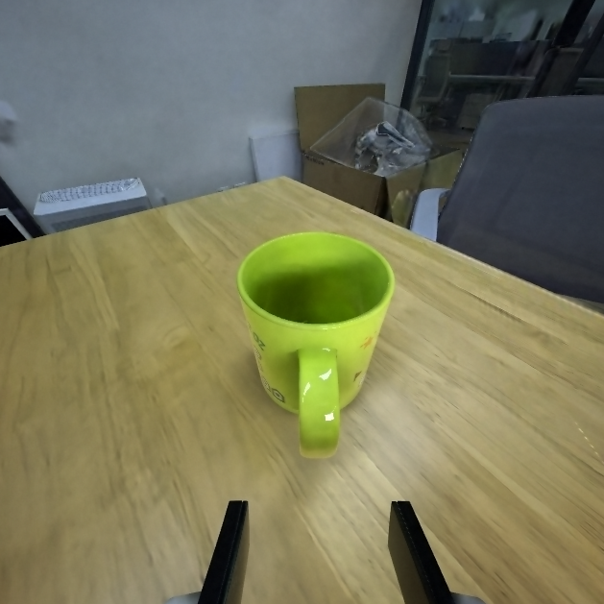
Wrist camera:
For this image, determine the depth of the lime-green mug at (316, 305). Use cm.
21.1

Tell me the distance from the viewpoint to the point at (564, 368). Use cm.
19.8

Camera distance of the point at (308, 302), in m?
0.208

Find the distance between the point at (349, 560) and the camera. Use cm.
12.3

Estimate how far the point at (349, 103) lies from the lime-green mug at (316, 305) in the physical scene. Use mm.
1654

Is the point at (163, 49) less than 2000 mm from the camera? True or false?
true

